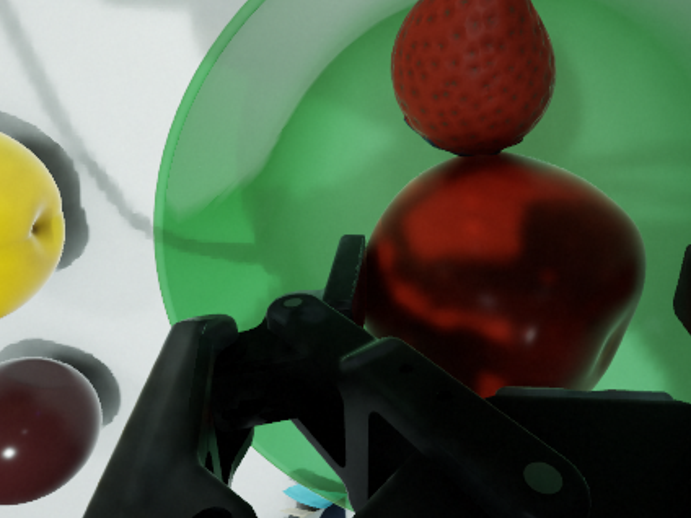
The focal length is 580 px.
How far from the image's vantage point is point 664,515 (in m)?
0.074

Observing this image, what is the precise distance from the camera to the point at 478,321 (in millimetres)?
128

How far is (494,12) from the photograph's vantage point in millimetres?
123

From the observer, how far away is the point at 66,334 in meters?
0.244

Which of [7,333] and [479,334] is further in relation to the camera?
[7,333]

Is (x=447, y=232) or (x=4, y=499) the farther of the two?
(x=4, y=499)

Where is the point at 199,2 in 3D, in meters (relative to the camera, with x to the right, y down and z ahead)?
(-0.043, -0.076, 0.172)

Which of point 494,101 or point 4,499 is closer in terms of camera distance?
point 494,101

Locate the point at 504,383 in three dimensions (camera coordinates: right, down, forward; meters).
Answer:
(0.036, 0.028, 0.130)

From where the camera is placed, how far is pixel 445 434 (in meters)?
0.080

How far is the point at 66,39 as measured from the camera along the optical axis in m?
0.182

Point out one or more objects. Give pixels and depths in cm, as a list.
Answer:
- dark fruit [23, 437]: 21.1 cm
- strawberry [470, 96]: 13.3 cm

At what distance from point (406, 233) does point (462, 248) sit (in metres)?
0.016

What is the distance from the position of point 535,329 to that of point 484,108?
0.175 ft

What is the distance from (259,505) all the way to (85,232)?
0.507ft

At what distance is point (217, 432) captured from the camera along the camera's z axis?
0.392 ft

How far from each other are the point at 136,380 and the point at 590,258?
0.197 metres

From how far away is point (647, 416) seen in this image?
0.090 meters
